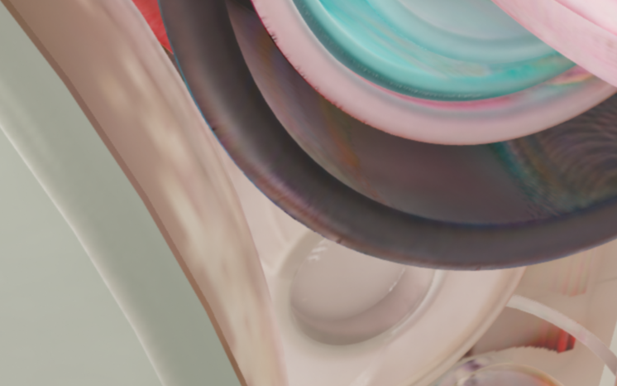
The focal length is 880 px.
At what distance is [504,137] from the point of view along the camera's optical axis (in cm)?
47.9

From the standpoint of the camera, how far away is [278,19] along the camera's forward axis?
0.39m

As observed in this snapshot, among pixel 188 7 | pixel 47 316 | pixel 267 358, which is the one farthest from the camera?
pixel 188 7

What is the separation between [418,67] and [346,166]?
0.304 feet

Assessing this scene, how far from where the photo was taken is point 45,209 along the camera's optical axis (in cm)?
15.1

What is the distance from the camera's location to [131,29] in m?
0.09

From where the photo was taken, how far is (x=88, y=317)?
0.16 meters

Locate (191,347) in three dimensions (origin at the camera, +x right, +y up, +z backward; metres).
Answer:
(-0.009, -0.012, -0.069)

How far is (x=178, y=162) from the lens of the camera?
8.6 cm

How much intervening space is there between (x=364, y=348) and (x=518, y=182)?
26.8 centimetres

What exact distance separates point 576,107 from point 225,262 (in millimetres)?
432

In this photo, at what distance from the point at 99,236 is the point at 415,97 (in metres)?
0.41

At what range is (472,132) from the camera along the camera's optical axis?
46.9cm

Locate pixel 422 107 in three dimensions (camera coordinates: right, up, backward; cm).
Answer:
(5.9, 4.4, -45.4)

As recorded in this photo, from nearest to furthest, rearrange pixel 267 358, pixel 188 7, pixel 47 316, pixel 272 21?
pixel 267 358 → pixel 47 316 → pixel 188 7 → pixel 272 21

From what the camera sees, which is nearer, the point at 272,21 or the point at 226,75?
the point at 226,75

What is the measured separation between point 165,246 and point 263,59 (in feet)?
1.42

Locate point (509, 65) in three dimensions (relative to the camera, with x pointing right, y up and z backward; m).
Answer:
(0.113, 0.071, -0.496)

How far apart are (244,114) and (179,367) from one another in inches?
10.68

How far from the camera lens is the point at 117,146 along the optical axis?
0.08m

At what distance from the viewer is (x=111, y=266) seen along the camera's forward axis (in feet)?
0.22

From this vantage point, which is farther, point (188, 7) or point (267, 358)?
point (188, 7)
